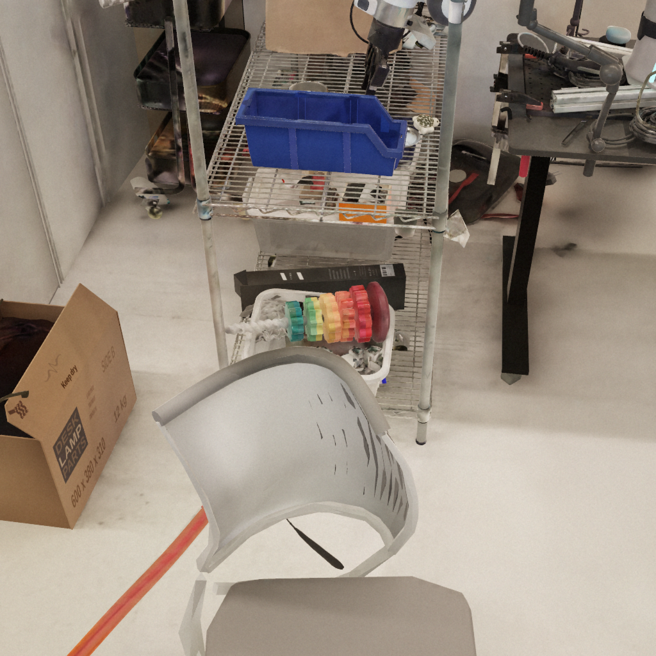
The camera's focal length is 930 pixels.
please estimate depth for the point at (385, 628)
4.9 ft

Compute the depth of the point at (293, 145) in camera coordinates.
6.6 ft

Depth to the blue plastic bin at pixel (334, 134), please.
6.5 ft

